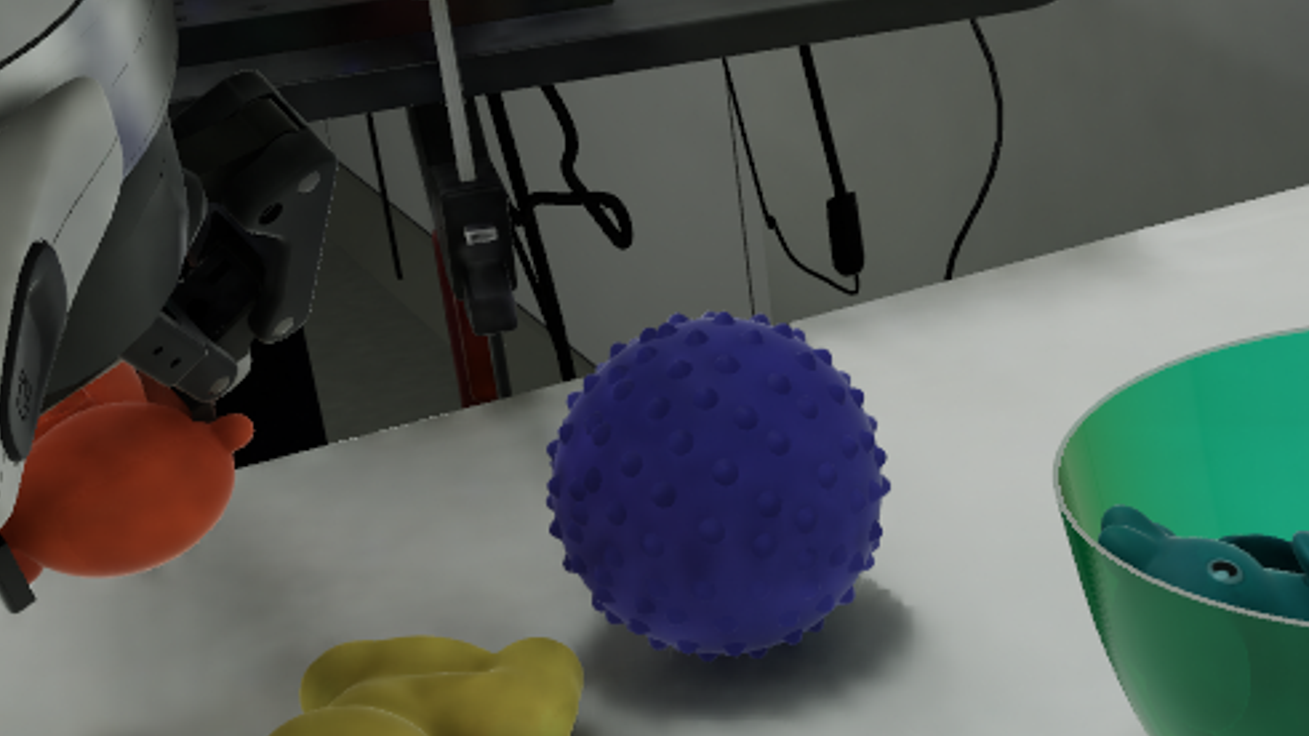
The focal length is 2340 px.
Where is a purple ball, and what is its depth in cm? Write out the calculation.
Pixel: (715, 428)
Edges: (546, 486), (890, 486)
Size in the image = 890 - 546 = 344 px
Real size ≈ 8.3 cm
Distance from the camera = focal length · real size / size in the image = 2340 · 8.3 / 344 = 56.5 cm
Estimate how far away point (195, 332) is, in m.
0.50
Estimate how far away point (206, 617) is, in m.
0.64
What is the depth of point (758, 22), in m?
0.75
